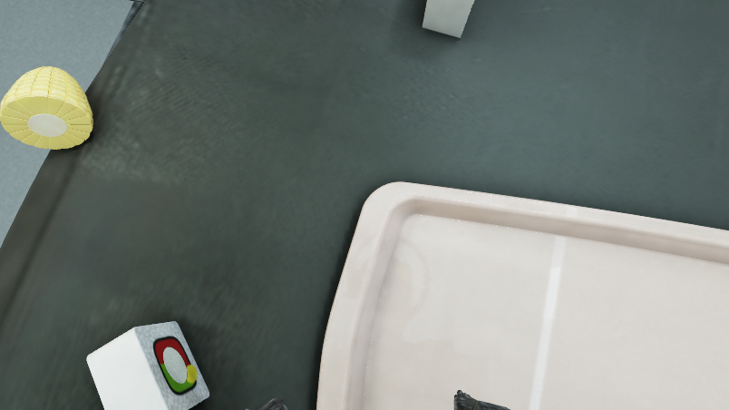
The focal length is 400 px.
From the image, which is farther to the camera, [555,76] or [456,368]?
[555,76]

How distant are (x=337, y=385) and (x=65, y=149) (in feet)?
0.614

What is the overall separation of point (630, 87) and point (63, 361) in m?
0.304

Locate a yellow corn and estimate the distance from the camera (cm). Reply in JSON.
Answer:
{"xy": [66, 110], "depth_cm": 18.3}

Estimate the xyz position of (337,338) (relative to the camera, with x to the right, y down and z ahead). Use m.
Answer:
(-0.012, 0.056, 0.174)

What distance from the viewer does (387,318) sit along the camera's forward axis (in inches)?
7.24

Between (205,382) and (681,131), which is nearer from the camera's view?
(205,382)

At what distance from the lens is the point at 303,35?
0.217m

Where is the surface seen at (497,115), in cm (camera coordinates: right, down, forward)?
(6.5, -4.5, 20.6)

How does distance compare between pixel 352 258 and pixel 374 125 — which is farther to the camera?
pixel 374 125

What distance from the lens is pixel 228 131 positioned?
0.206 meters

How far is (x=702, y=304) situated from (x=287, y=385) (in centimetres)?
17.9

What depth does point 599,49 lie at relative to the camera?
21.3 centimetres

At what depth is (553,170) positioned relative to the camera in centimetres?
20.0

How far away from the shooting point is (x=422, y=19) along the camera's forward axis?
0.218m

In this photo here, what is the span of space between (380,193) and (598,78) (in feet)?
0.411

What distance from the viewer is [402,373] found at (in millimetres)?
179

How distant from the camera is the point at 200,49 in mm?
217
